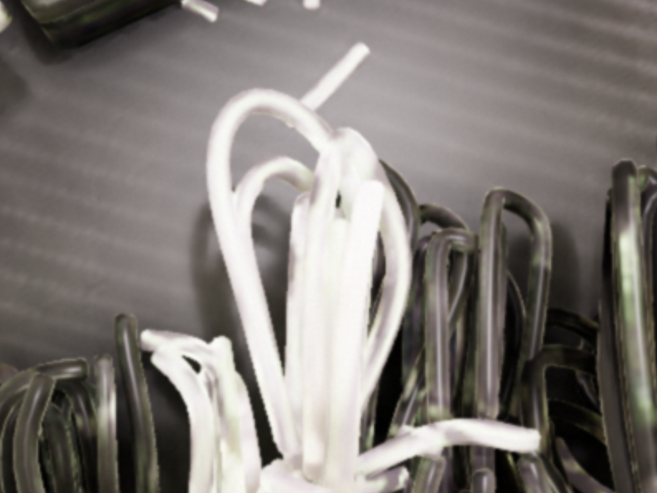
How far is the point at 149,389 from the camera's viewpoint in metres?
0.13

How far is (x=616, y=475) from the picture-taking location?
0.10 metres

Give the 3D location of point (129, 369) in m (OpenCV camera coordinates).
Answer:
(-0.030, 0.019, 0.108)

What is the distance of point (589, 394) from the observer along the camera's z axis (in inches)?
5.49

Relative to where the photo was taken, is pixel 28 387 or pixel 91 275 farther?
pixel 91 275

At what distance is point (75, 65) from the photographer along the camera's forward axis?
0.14 m

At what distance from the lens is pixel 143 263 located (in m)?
0.14

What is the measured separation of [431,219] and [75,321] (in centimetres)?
6.7

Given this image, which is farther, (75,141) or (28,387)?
(75,141)

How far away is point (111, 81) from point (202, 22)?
0.81 inches

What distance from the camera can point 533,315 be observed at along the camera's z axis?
0.386ft

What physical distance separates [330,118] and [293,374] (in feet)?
0.20

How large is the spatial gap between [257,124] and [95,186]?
0.03 m

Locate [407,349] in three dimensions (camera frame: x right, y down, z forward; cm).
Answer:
(1.3, 1.8, 12.6)

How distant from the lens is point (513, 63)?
0.15 meters

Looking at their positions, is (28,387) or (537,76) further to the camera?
(537,76)

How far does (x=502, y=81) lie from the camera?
0.481 feet
